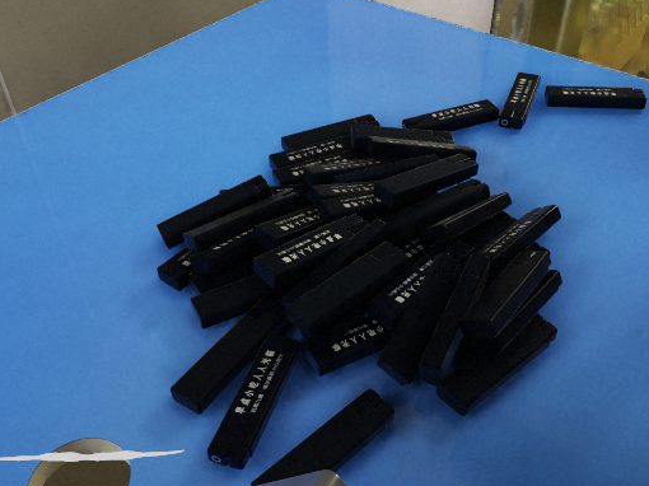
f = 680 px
From the viewpoint of this photo, the black lighter at (344, 424) is 33.3 centimeters away.
Seen from the camera, the point at (523, 135) lies at a depth of 54.6 centimeters.
The point at (171, 294) sits 42.2 centimeters from the camera.
The camera is separated from the point at (316, 251) by 39.6 centimeters.
The black lighter at (344, 424) and the point at (523, 135) sit about 31.3 centimeters from each other.
In this image, the depth of the point at (272, 477) is roughly 31.2 centimeters.
The estimated distance from the point at (563, 69) to the point at (141, 281) is 42.7 centimeters.
